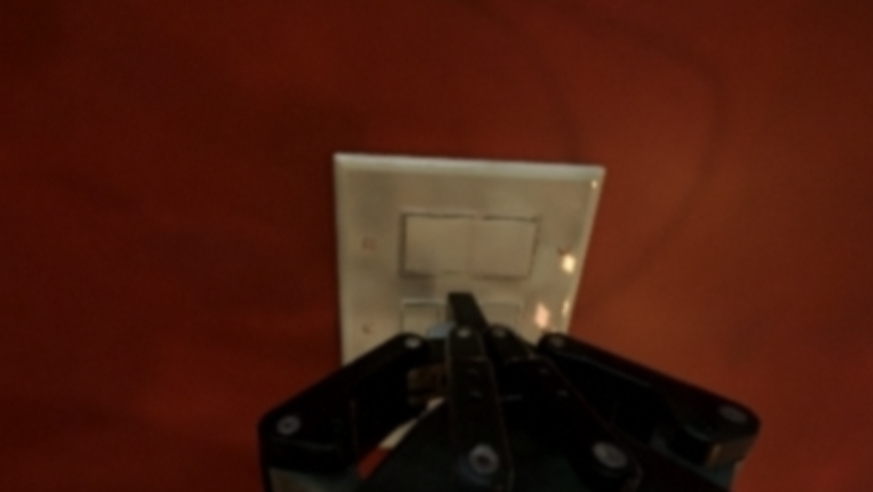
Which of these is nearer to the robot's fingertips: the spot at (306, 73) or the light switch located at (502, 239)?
the light switch located at (502, 239)
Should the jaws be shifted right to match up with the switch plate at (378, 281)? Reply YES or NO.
NO
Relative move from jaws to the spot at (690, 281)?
right by 5.3 inches / up by 0.0 inches / forward by 1.0 inches
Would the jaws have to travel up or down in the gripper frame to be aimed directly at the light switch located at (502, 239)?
up
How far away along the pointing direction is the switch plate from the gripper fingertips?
0.6 inches
